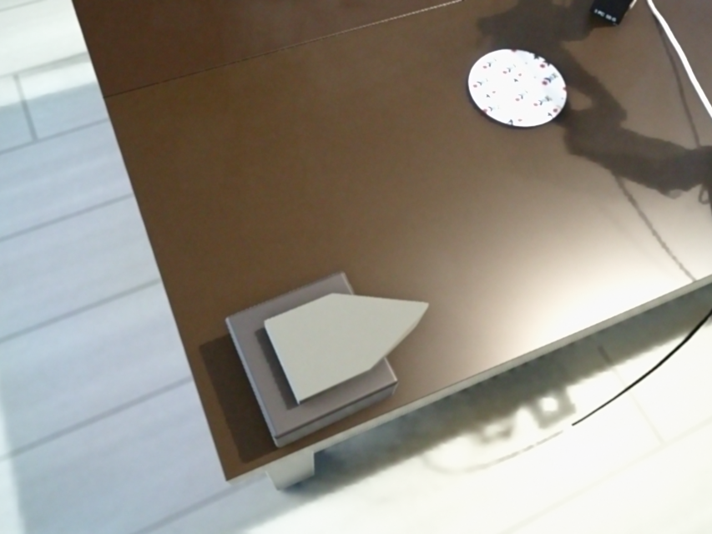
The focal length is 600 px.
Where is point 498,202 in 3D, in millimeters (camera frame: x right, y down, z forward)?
(133, -60, 562)

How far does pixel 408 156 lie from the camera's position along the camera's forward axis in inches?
22.80

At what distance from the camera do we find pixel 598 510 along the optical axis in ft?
2.721

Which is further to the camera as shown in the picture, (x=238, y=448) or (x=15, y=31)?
(x=15, y=31)

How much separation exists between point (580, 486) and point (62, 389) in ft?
2.443

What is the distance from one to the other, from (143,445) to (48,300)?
27.5cm

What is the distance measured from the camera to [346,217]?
546 millimetres

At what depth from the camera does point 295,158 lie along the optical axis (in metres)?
0.570

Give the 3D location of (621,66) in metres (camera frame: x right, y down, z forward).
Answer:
(0.284, -0.215, 0.646)

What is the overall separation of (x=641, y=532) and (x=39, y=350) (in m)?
0.887

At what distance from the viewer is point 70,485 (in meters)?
0.805

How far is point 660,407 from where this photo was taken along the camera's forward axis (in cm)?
89.7

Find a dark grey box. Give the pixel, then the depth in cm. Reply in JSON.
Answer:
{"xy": [248, 340], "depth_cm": 44.9}

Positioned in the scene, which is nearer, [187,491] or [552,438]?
[187,491]

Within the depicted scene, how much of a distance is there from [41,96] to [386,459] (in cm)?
87.2

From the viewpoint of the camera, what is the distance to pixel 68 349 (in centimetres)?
88.4

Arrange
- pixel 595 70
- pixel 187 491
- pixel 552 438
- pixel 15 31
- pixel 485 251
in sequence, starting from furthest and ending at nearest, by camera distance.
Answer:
1. pixel 15 31
2. pixel 552 438
3. pixel 187 491
4. pixel 595 70
5. pixel 485 251

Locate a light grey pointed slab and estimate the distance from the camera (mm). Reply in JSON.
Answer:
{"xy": [310, 357], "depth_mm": 432}

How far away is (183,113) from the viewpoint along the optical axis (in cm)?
58.6
